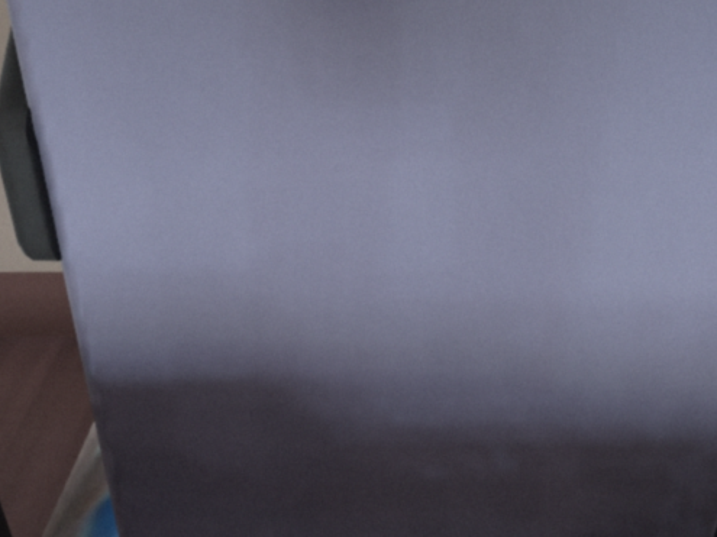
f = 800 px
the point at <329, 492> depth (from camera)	3.5 inches
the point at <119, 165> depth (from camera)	2.8 inches
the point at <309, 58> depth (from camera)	2.6 inches
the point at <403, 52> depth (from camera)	2.6 inches
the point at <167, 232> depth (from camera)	2.9 inches
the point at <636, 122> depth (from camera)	2.6 inches
